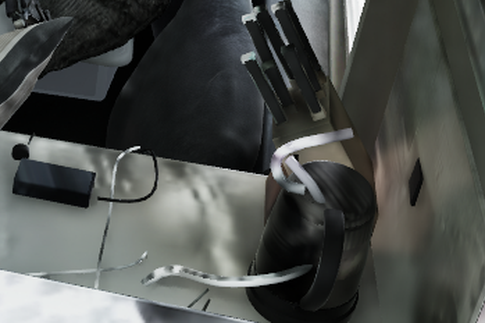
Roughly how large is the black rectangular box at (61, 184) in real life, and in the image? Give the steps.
Actual size ~ 11.0 cm
Endpoints: (15, 175), (93, 190)
Apparent size = sqrt((93 - 15)**2 + (190 - 175)**2) = 79 px
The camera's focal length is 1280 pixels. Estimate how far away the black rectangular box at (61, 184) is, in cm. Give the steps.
Distance = focal length * actual size / apparent size = 1280 * 11.0 / 79 = 178.2 cm
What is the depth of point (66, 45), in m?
2.630
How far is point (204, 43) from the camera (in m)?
2.424
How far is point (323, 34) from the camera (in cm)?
259.5
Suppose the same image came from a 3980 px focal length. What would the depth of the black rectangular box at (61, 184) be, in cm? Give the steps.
Distance = focal length * actual size / apparent size = 3980 * 11.0 / 79 = 554.2 cm
